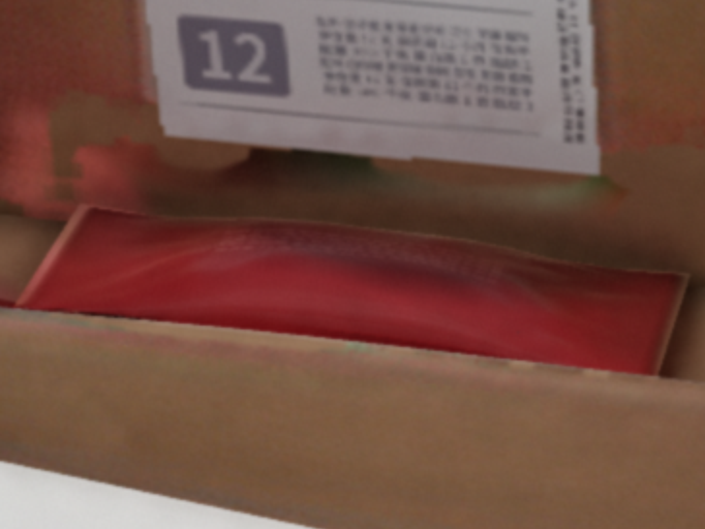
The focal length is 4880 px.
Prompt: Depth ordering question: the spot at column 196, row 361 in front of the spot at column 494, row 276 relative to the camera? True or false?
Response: true

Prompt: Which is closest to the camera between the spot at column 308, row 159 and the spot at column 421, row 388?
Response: the spot at column 421, row 388

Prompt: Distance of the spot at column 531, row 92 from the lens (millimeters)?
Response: 837 mm

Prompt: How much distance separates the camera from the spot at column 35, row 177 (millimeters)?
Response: 870 mm

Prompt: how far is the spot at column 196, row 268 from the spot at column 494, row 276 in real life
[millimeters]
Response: 51 mm

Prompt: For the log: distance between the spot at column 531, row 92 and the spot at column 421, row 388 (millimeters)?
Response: 156 mm

